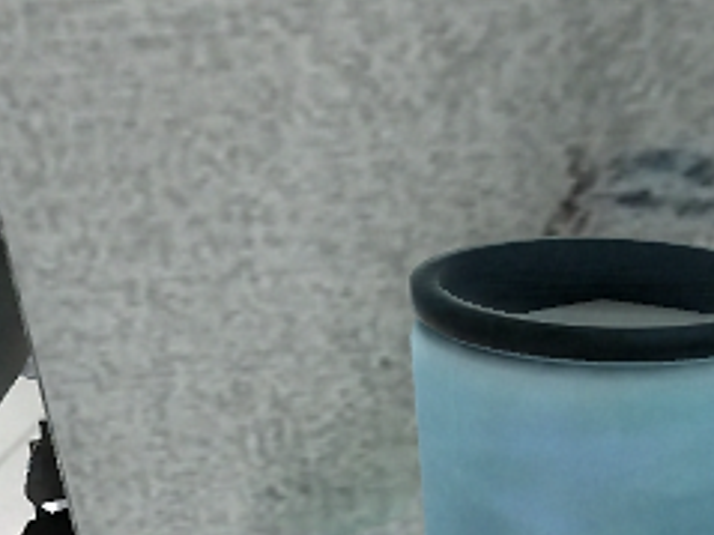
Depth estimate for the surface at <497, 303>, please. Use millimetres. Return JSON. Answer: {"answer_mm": 166}
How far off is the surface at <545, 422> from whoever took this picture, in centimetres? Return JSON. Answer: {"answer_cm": 14.7}
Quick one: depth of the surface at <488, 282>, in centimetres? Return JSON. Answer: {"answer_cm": 17.6}
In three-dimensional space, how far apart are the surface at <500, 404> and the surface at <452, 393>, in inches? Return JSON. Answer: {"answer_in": 0.3}
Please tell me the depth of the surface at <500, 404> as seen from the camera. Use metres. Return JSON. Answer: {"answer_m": 0.149}
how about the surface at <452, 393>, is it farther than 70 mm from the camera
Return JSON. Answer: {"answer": true}
